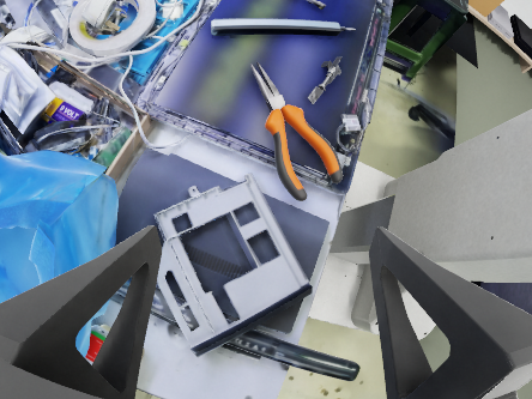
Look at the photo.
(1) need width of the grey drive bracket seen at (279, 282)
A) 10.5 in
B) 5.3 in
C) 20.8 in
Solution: B) 5.3 in
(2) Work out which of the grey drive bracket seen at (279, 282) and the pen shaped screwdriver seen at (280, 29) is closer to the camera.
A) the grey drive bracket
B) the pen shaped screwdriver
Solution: A) the grey drive bracket
